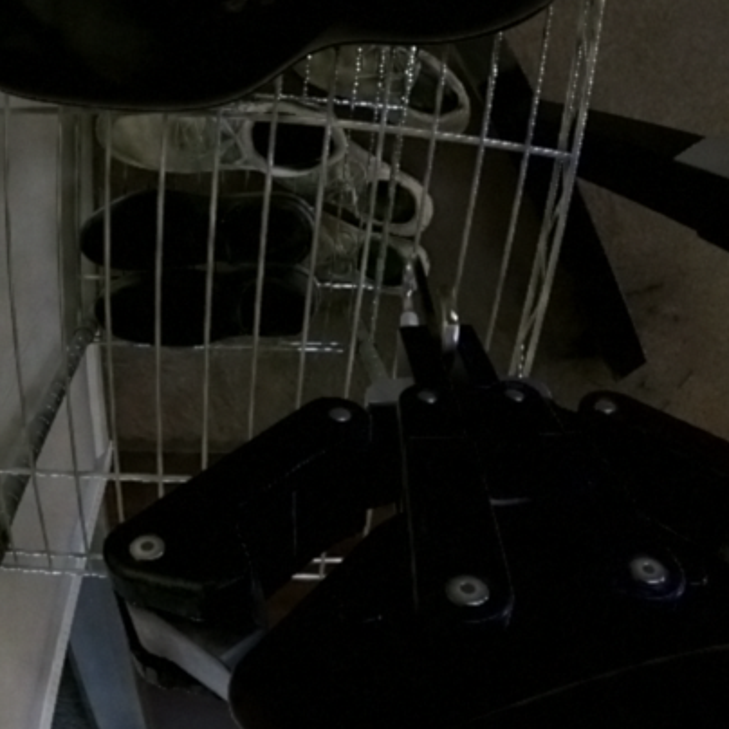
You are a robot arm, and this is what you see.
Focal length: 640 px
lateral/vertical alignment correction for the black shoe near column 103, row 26 12.1 cm left; 10.4 cm up
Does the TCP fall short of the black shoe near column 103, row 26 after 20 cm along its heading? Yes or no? no
